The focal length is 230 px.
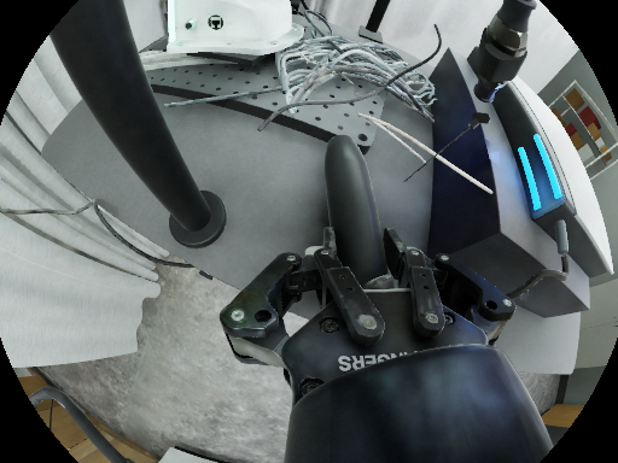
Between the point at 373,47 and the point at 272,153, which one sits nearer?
the point at 272,153

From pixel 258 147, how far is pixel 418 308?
0.198 m

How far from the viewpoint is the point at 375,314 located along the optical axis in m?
0.075

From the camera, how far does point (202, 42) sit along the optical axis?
0.200m

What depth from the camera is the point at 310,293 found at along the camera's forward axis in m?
0.171

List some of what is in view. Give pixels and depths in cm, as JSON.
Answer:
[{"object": "light grey rectangular panel", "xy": [542, 162], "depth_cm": 11.1}]

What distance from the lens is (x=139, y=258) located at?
814 mm

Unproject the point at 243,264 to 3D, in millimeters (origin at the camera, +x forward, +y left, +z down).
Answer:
(170, 51, 26)

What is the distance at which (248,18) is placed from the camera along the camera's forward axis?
17.8 cm

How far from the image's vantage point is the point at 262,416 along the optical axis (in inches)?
33.34

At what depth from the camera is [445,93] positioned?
24.8 centimetres

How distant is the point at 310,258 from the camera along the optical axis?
12.9 cm

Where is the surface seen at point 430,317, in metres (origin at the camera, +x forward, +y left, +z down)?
(0.070, -0.045, 0.032)

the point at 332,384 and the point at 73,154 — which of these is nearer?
the point at 332,384

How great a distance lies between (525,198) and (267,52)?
322 mm

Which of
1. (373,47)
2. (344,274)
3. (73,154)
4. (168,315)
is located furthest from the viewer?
(168,315)

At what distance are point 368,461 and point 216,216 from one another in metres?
0.175
